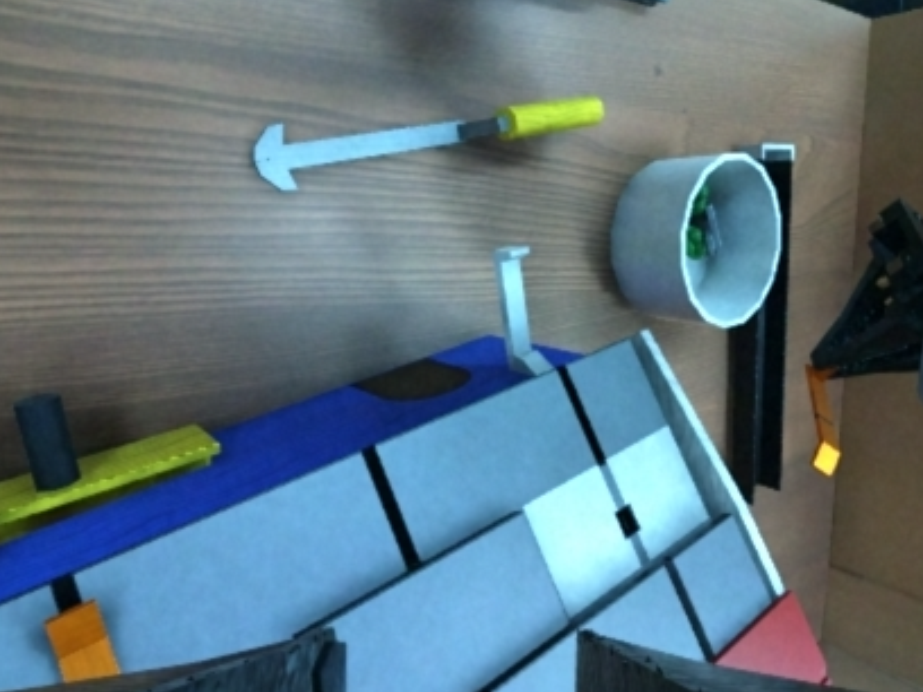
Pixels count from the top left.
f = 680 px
end effector lateral offset to the orange strip located at (829, 444): 0.20 m to the right.
gripper-frame offset to the spot at pixel (59, 234): 0.21 m to the left, 0.09 m up and 0.24 m forward.
the spot at pixel (383, 690) position wrt fingertips: 0.03 m to the left, 0.09 m down and 0.15 m forward.
